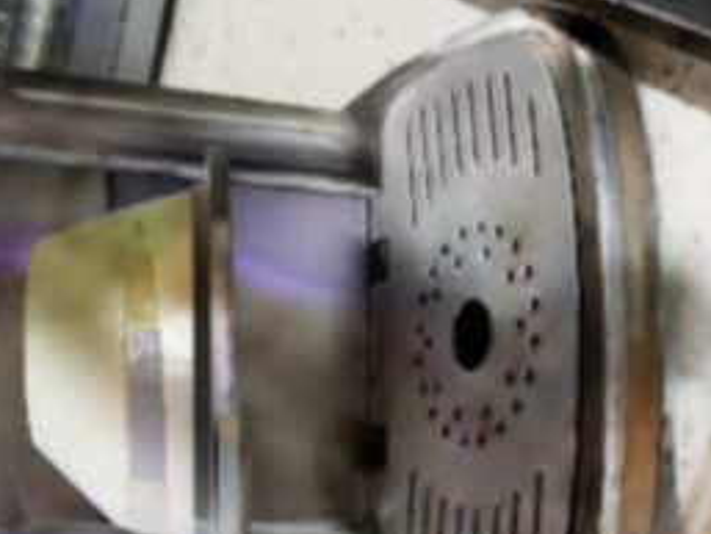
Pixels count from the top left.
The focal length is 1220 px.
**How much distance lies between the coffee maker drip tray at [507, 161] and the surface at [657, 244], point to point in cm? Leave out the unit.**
4.3

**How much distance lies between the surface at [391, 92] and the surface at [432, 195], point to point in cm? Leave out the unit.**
4.6

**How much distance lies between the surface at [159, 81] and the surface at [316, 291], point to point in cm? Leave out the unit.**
29.8

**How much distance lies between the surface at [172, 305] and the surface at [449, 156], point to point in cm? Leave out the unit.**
13.7

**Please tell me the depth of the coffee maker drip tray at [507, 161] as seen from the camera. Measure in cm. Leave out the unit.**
30.5

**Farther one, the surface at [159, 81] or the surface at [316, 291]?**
surface at [159, 81]

